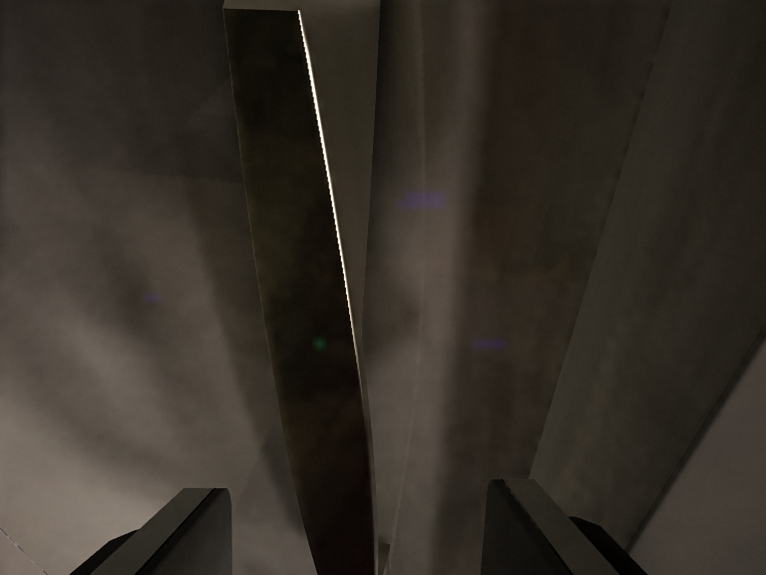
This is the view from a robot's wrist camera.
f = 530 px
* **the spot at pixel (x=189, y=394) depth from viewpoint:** 12.3 cm
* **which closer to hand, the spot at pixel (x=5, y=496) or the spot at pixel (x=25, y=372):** the spot at pixel (x=25, y=372)
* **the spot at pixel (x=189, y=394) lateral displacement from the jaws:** 4.1 cm left
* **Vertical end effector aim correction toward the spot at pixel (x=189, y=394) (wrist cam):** up
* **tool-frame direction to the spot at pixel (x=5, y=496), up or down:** down
